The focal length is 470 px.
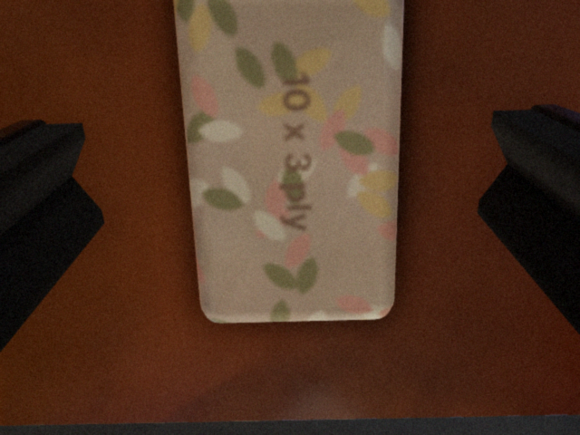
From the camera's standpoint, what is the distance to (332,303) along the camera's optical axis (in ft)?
0.464

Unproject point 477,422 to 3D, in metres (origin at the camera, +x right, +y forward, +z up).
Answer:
(0.010, 0.025, -0.011)

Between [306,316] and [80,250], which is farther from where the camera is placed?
[306,316]

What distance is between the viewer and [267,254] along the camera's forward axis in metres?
0.137

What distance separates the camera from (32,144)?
0.255ft

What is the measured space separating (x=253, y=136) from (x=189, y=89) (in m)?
0.021

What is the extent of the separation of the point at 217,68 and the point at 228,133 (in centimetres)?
1.7

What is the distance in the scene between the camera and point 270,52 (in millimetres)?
122

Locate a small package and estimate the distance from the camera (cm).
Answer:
(275, 224), 13.5 cm

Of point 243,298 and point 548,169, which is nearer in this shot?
point 548,169

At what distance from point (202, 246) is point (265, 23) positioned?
0.064 metres

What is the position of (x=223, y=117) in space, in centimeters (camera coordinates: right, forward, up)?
(-1.8, 12.7, 2.7)

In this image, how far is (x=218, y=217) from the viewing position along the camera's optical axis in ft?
0.441

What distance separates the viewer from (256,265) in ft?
0.454

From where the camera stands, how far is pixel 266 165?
13.0cm

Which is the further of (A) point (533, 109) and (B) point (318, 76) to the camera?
(B) point (318, 76)

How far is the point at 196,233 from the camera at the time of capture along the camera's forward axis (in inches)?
5.45

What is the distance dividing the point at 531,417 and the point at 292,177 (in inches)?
4.30
